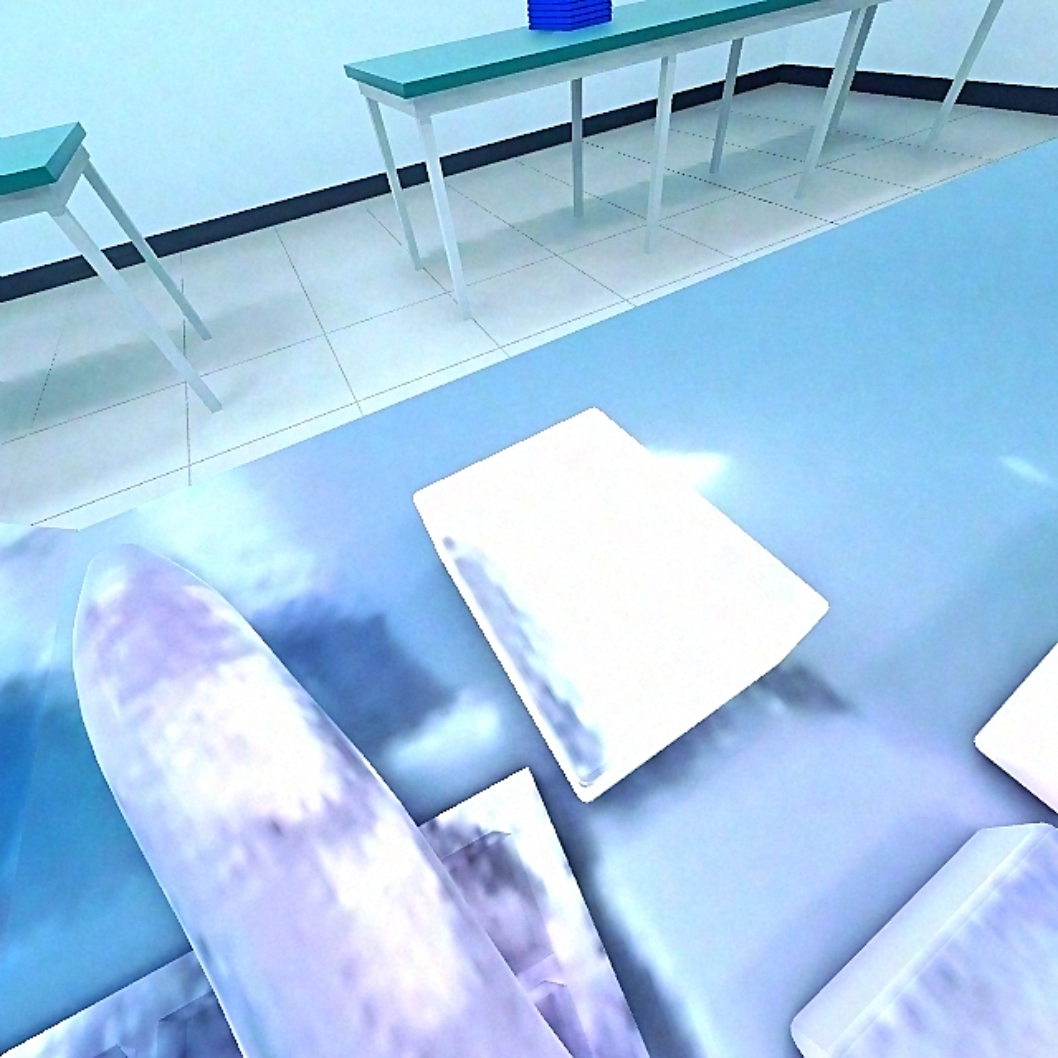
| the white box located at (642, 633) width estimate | 5 in |
